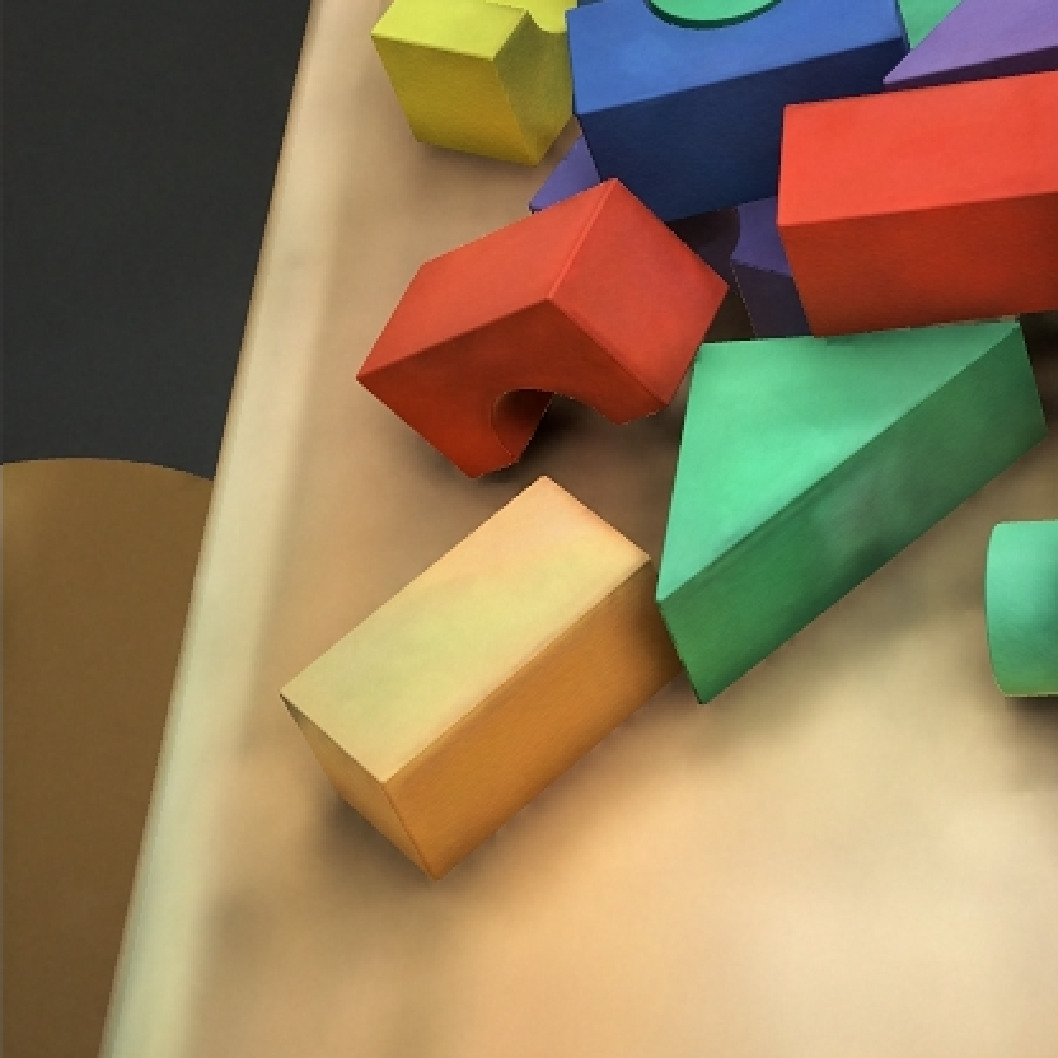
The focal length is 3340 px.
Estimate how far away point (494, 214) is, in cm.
83.9
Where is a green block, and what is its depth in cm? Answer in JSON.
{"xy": [794, 515], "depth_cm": 71.3}
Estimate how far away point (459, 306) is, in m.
0.748
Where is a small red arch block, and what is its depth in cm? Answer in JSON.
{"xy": [530, 303], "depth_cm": 71.8}
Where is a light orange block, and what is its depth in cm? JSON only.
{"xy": [448, 710], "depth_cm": 69.2}
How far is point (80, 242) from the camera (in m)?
2.376
